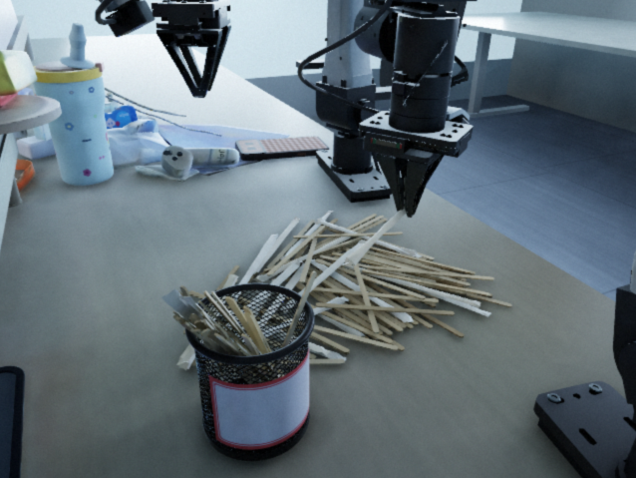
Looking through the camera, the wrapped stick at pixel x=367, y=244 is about 0.50 metres away.
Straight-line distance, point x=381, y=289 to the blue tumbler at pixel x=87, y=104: 0.53 metres.
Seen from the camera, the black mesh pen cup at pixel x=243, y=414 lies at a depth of 0.36 metres.
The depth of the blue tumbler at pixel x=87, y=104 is 0.77 metres.
